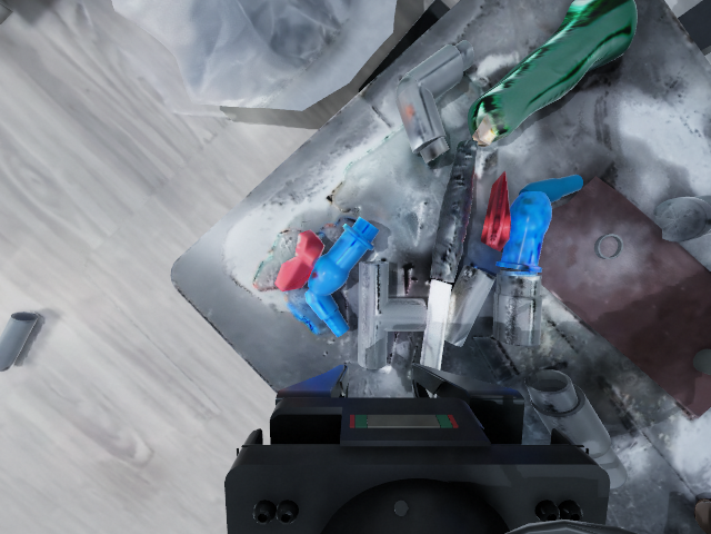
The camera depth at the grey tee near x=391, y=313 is 19.2cm.
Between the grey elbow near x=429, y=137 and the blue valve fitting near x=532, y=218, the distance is 9.6cm.
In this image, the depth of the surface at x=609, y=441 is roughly 19.3cm.
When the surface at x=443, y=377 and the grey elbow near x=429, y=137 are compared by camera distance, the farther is the grey elbow near x=429, y=137.
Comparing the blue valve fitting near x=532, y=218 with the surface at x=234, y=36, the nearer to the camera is the blue valve fitting near x=532, y=218.
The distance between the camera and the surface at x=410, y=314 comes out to 19.2cm.
